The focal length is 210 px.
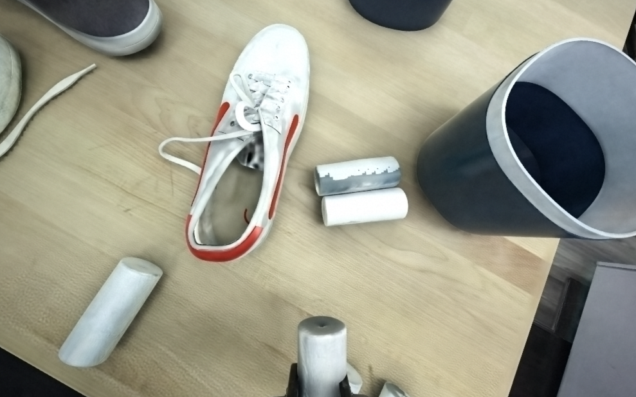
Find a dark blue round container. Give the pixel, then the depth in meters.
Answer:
(517, 133), 0.246 meters

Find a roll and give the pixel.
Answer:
[320, 337]

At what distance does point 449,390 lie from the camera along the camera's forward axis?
20.8 cm

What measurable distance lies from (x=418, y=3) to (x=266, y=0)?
0.580 feet

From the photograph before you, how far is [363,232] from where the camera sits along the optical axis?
0.225m

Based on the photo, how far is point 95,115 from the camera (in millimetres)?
217

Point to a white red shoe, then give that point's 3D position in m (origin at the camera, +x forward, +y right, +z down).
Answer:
(244, 141), at (0.165, -0.058, -0.044)

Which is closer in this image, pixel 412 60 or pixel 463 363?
pixel 463 363

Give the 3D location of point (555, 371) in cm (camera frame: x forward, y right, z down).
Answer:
(107.9, 119.8, 88.0)

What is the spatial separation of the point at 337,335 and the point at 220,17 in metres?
0.345

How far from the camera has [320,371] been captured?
0.126 metres

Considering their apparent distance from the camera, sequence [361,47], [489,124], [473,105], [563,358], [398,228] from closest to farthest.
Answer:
[489,124], [473,105], [398,228], [361,47], [563,358]

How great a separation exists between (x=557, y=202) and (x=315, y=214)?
0.240 metres

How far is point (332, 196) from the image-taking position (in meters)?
0.203

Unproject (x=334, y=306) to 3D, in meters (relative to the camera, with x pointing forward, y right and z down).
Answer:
(0.210, 0.016, 0.108)

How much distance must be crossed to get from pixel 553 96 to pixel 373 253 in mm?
222

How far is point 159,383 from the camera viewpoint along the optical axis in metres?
0.185

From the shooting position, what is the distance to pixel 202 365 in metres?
0.191

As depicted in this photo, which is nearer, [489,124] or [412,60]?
[489,124]

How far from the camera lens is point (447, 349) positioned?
21.4 cm
